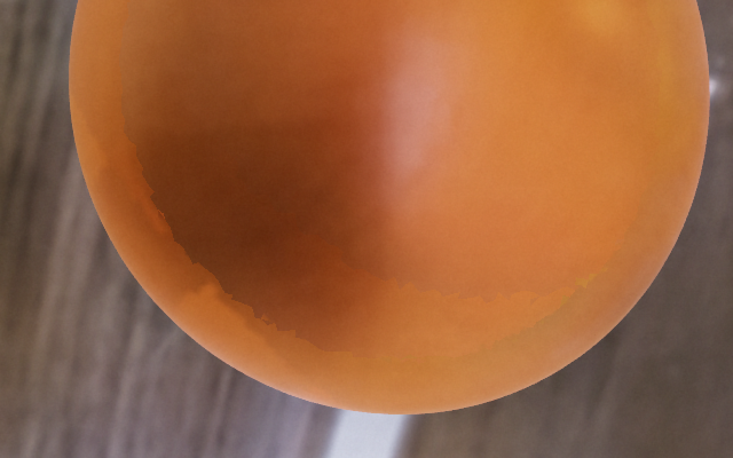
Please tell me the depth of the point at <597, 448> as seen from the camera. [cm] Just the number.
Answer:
15.4
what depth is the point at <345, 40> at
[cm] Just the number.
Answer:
7.5
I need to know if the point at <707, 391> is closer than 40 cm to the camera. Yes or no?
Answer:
Yes
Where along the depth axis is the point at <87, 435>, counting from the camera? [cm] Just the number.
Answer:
15.4
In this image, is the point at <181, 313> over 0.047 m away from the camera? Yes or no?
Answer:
Yes
